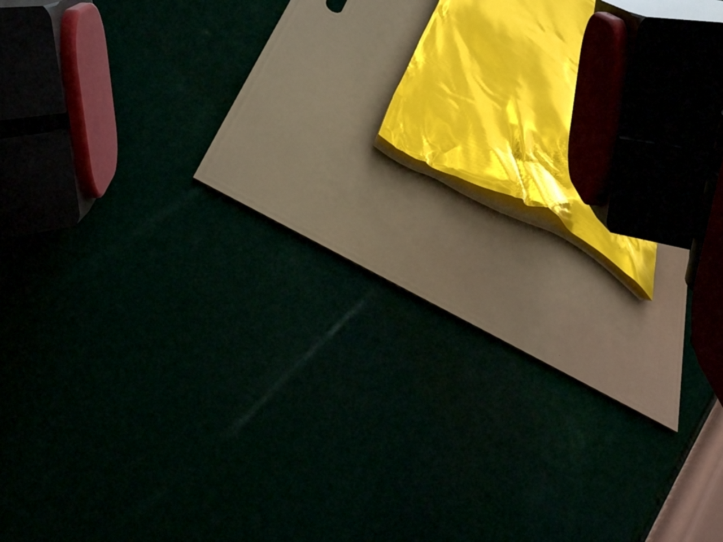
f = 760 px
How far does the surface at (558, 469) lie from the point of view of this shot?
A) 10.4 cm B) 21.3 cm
B
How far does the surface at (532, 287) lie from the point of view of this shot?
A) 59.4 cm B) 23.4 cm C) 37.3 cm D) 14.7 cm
B
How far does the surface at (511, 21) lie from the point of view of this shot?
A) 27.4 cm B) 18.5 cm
A
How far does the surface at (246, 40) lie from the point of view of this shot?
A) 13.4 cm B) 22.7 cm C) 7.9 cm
B
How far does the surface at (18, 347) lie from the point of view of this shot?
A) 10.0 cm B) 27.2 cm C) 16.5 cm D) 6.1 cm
C
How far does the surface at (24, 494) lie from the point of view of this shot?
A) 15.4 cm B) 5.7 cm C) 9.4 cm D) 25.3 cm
A
